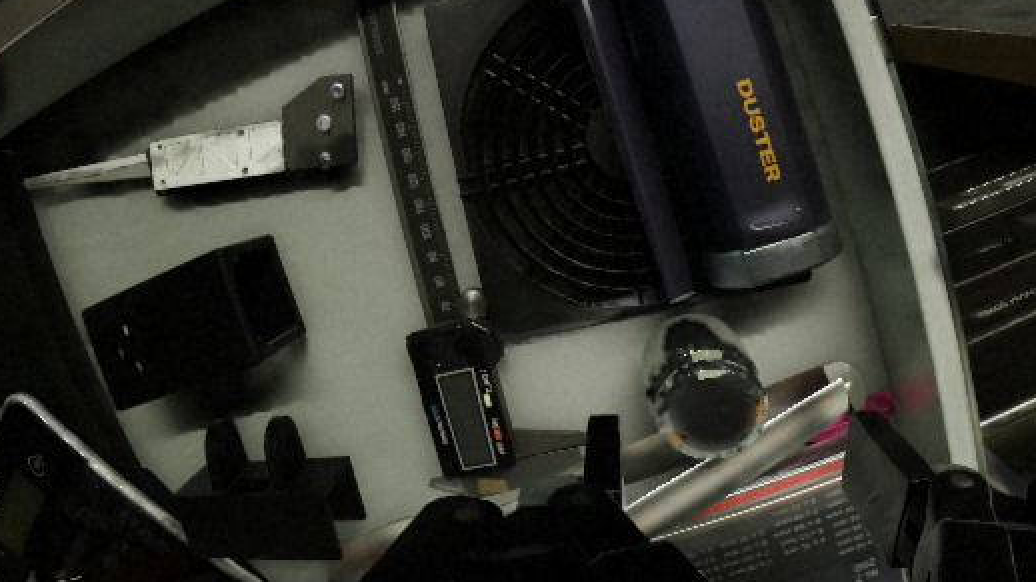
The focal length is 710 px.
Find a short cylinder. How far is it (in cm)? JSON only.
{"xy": [731, 411], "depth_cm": 21.2}
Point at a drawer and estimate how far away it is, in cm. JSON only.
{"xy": [981, 297], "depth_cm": 42.7}
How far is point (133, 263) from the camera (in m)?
0.28
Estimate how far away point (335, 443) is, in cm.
28.5
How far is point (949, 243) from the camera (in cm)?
56.4
